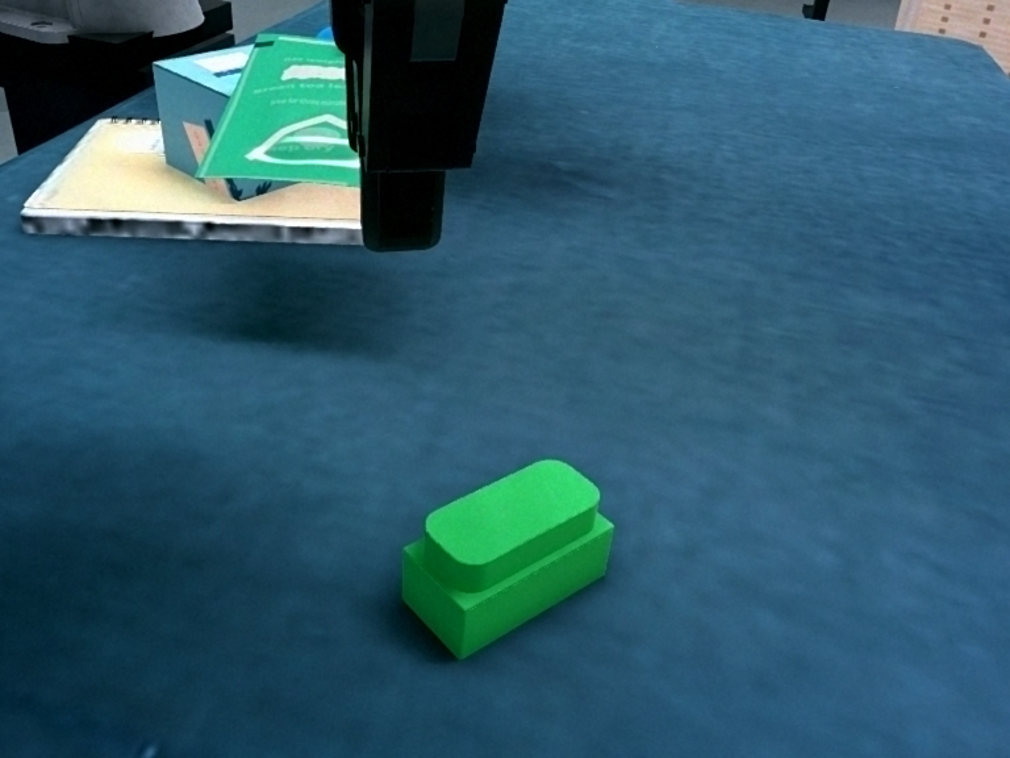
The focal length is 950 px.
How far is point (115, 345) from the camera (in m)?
0.422
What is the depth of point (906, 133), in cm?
77.3
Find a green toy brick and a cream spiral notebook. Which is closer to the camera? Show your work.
Green toy brick: at (476, 550), depth ≈ 28.3 cm
Cream spiral notebook: at (97, 170), depth ≈ 55.3 cm
Comparison: 28.3 < 55.3
Closer to the camera: green toy brick
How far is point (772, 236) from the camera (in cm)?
58.0
